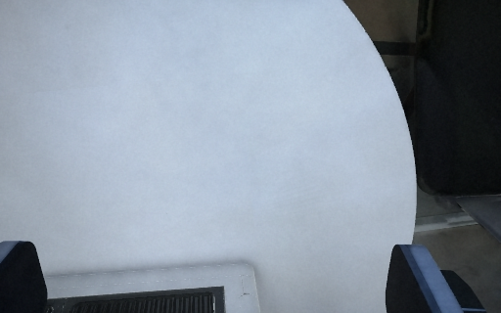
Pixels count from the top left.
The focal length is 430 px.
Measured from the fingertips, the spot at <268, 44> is 39.1 cm away.
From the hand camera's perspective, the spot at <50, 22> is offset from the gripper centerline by 0.1 cm up.
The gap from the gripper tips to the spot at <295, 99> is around 40.4 cm.
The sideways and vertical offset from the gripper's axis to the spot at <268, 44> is 3.0 cm right and 2.6 cm down.
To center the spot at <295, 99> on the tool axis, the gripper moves 6.2 cm right and 9.0 cm down.
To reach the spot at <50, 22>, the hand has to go left.
